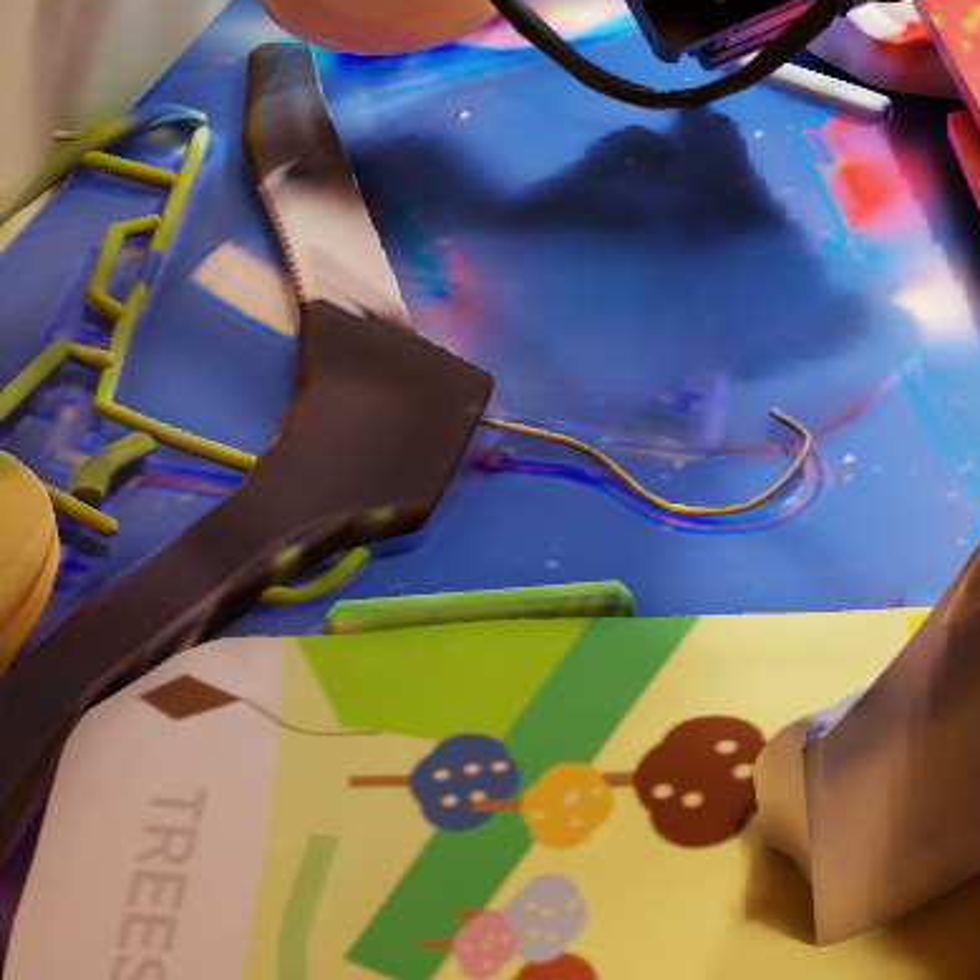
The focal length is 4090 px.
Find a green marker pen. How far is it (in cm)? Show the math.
Position in the image: (595, 603)
Endpoints: (325, 617), (631, 597)
Apparent span = sqrt((631 - 325)^2 + (617 - 597)^2) = 307 px
True span: about 8.2 cm
Depth = focal length * true span / apparent span = 4090 * 8.2 / 307 = 109.2 cm
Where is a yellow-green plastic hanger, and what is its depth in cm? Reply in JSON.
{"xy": [124, 122], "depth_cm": 125.7}
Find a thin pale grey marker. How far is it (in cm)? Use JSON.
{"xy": [883, 112], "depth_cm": 127.9}
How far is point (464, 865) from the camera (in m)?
1.018
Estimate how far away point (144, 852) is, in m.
1.023
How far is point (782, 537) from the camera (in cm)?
113.1
